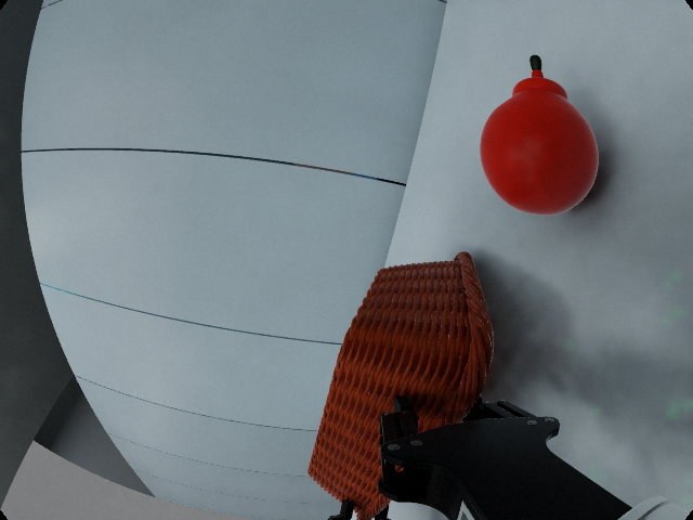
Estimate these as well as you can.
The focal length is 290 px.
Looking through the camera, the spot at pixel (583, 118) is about 11.9 cm away.
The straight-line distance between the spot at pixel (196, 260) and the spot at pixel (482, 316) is 59.0 cm.
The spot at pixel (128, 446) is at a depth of 92.2 cm.
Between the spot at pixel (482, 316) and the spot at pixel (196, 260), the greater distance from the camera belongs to the spot at pixel (196, 260).
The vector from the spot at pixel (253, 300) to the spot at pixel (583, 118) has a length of 65.1 cm.
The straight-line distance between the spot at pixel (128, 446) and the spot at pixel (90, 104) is 141.3 cm.
